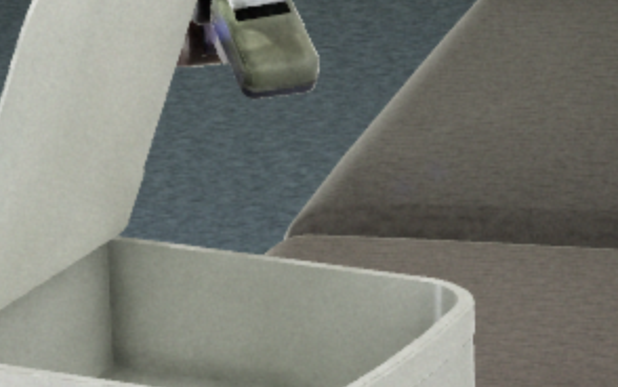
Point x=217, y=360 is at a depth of 1.5 m.
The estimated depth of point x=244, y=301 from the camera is 1.5 m.
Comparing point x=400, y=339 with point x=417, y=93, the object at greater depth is point x=417, y=93.
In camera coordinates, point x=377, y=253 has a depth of 3.1 m.
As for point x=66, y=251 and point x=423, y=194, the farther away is point x=423, y=194.
